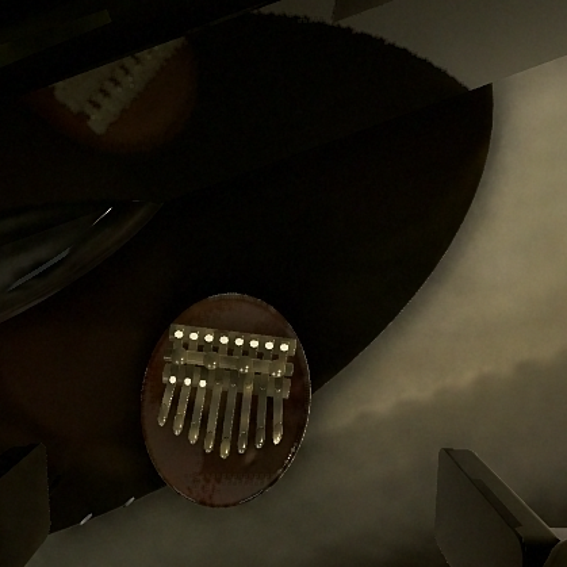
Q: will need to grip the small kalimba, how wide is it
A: 2.2 inches
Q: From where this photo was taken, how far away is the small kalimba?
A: 6.1 inches
